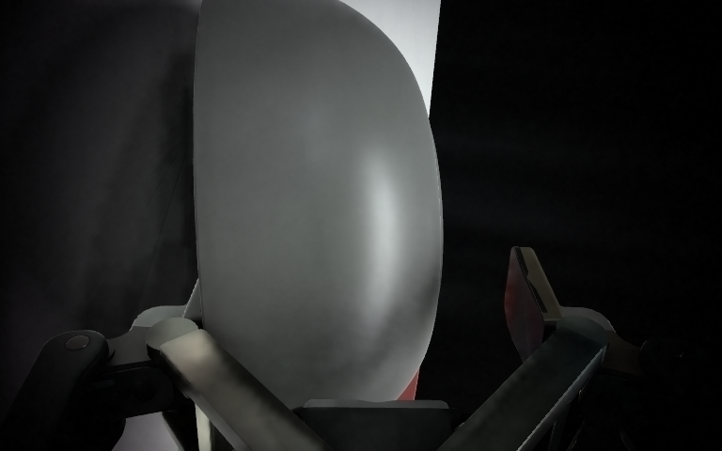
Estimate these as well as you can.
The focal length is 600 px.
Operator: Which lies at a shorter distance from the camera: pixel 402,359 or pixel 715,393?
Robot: pixel 715,393
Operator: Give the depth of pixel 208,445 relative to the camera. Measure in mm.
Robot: 128
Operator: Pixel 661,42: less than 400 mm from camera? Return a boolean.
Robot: false
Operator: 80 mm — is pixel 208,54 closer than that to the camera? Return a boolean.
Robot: false
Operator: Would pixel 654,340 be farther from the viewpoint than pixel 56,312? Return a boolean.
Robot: false
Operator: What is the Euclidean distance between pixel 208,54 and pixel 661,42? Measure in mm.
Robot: 936
